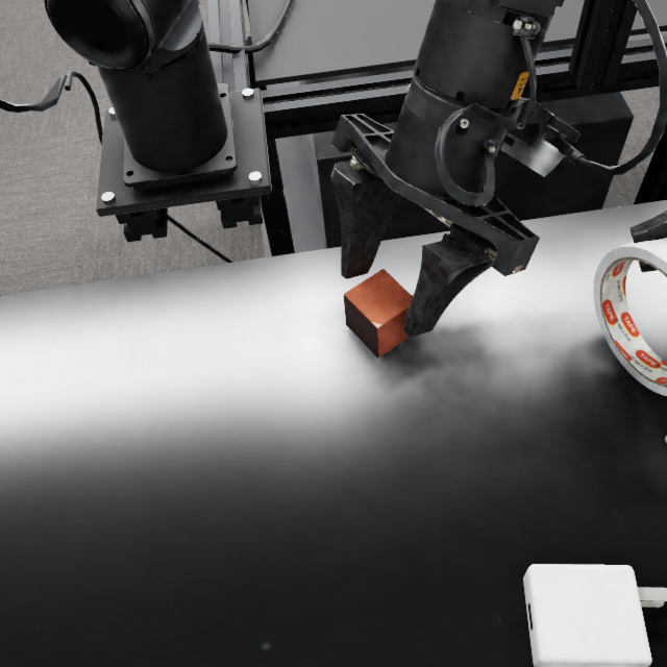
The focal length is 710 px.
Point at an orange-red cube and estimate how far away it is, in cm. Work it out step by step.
Location: (366, 306)
Opposite edges: (360, 283), (401, 342)
Span in the image = sqrt((401 - 360)**2 + (342 - 283)**2) = 72 px
Physical span ~ 4.7 cm
Depth = focal length * physical span / span in the image = 710 * 4.7 / 72 = 46.3 cm
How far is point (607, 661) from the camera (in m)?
0.332
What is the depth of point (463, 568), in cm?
38.3
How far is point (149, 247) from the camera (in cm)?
151.2
